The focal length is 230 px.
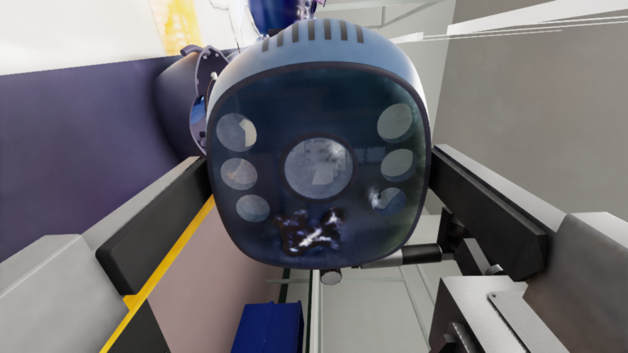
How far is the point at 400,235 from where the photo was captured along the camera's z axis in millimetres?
83

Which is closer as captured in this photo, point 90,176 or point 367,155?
point 367,155

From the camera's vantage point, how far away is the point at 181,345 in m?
1.345

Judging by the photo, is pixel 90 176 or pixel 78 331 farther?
pixel 90 176

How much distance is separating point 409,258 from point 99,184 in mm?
699

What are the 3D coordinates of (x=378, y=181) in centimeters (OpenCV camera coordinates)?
(2.0, 0.2, 7.3)

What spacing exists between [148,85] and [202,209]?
0.127 m

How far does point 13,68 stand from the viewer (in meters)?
0.101

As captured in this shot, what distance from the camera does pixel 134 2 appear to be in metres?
0.169

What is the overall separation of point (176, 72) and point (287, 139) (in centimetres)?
15.0

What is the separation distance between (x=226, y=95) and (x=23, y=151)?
110 mm

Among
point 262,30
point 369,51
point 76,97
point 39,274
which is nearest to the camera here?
point 39,274

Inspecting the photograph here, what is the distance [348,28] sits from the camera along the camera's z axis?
70 millimetres

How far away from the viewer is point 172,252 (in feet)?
0.646

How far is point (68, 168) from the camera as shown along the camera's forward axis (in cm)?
11.8

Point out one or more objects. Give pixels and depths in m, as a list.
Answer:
- dark rounded housing (356, 108): 0.063 m

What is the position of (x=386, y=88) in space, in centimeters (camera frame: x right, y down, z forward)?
(1.9, -2.3, 6.0)

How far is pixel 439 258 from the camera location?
26.26 inches
